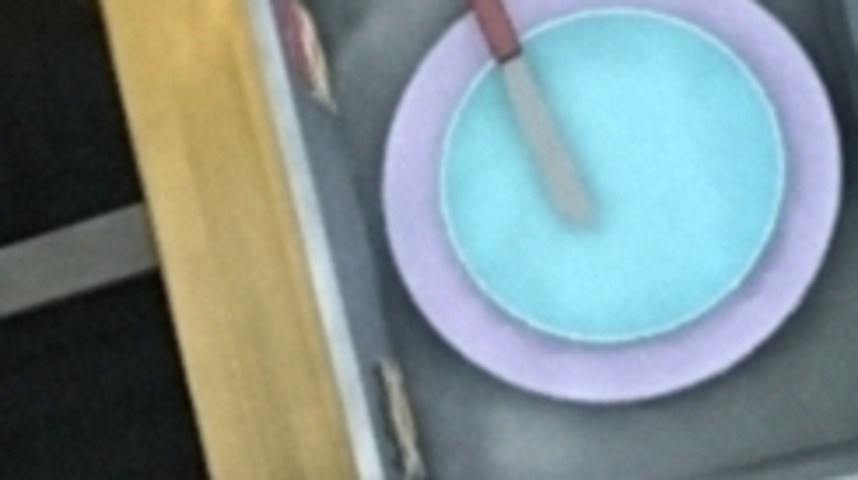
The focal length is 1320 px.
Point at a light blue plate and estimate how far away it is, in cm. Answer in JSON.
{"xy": [639, 85], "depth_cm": 72.3}
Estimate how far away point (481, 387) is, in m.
0.741
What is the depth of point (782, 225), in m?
0.699
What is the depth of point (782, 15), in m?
0.711
